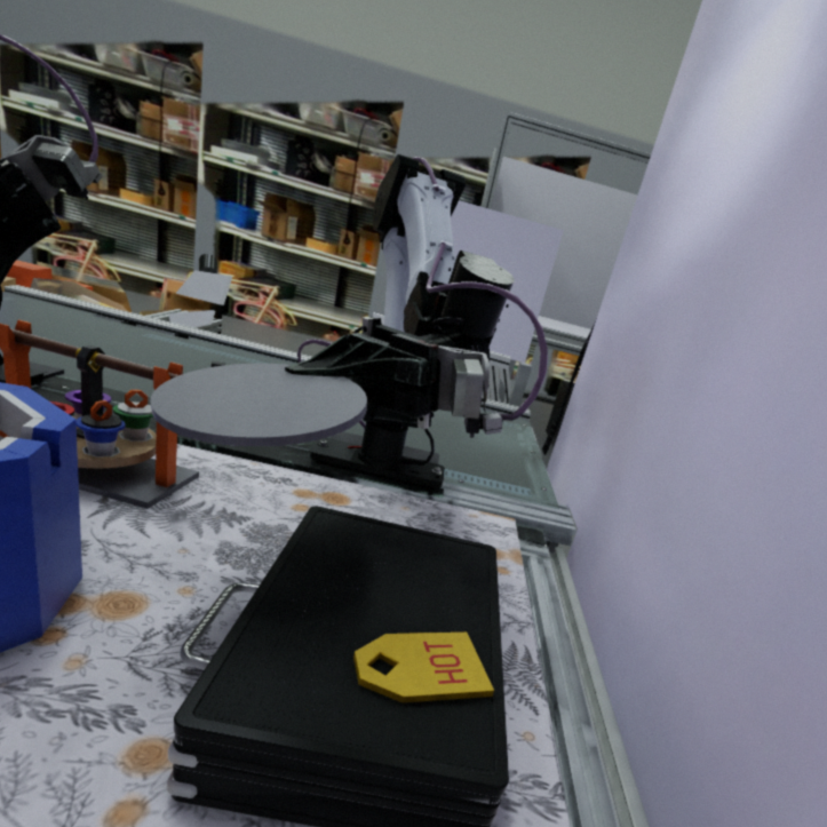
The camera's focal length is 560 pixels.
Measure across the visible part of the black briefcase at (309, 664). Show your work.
True span ≈ 24.8 cm
Edges: (184, 642), (504, 700)
Apparent span = √((504 − 184)² + (700 − 642)²) = 325 px
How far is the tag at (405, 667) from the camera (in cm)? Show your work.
True span ≈ 9.3 cm
Edges: (355, 669), (482, 665)
Apparent span = √((482 − 355)² + (669 − 665)²) = 127 px
Depth = focal length × true span / apparent span = 560 × 9.3 / 127 = 41.0 cm
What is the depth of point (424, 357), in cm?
49.3
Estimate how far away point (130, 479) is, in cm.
64.3
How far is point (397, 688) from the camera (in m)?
0.370
